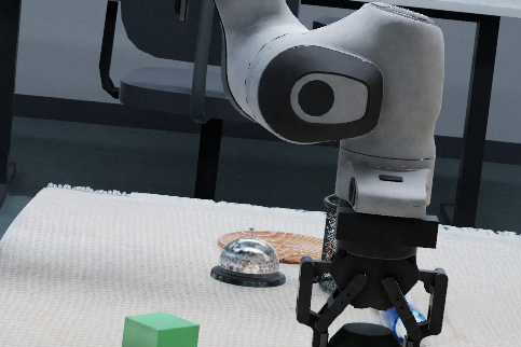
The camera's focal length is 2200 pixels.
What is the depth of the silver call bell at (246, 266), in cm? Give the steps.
Real span ≈ 6.9 cm
Edge pixels: (226, 244), (265, 287)
Apparent span = √((265 − 226)² + (287 − 244)²) = 58 px
Depth = focal length × real span ÷ apparent span = 2200 × 6.9 ÷ 58 = 261.7 cm
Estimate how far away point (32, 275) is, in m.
2.392
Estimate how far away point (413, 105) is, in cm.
196.2
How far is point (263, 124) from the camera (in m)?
1.955
